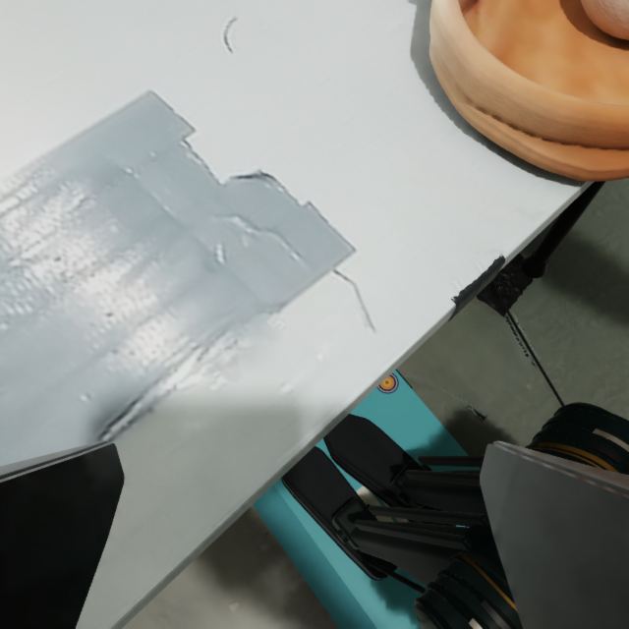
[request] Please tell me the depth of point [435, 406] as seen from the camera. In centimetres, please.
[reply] ~116.0 cm
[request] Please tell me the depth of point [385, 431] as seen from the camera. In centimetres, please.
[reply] ~112.2 cm
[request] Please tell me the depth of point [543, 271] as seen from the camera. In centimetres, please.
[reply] ~126.1 cm
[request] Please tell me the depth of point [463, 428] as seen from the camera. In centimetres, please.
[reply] ~114.5 cm
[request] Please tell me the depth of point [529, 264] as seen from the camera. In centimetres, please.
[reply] ~125.7 cm
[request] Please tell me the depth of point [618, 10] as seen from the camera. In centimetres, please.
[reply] ~40.6 cm
